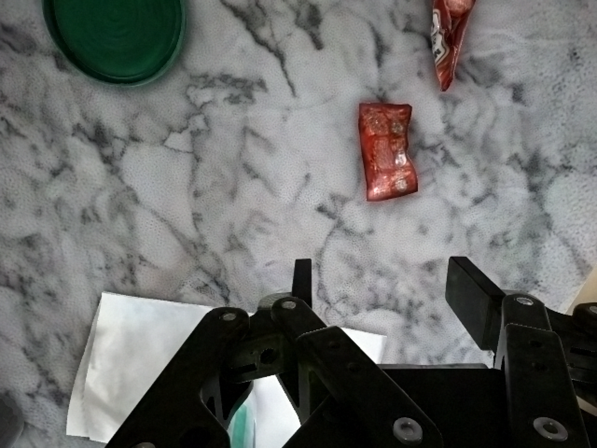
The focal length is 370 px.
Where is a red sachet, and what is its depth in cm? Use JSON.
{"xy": [391, 176], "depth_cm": 25.3}
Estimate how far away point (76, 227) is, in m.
0.275
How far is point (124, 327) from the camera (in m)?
0.293
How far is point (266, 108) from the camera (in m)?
0.251
